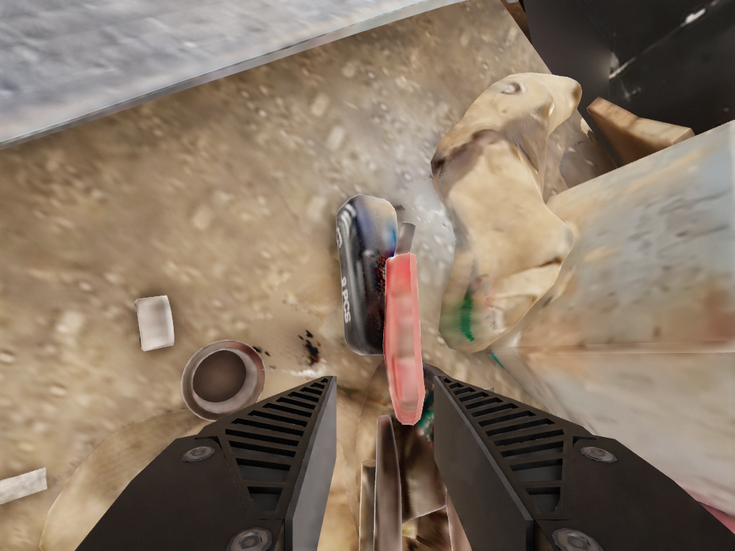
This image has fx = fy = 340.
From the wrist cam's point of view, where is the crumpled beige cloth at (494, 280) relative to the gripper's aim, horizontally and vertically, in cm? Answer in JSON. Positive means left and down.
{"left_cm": -9.3, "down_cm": -4.4}

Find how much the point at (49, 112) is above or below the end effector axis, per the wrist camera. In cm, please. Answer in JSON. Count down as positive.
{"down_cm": -11.1}

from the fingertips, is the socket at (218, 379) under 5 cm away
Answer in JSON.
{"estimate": false}

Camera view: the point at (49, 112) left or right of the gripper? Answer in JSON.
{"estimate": "left"}

